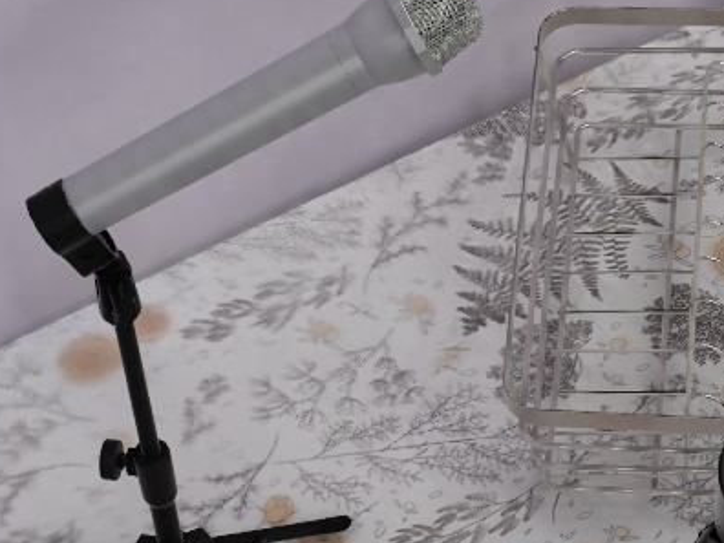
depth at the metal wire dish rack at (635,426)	6.3 ft
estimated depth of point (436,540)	6.6 ft
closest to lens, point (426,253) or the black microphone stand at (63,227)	The black microphone stand at (63,227)
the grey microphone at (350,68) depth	5.6 ft
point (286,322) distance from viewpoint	7.0 ft
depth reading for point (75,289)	7.0 ft
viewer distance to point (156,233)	7.1 ft
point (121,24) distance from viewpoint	6.6 ft
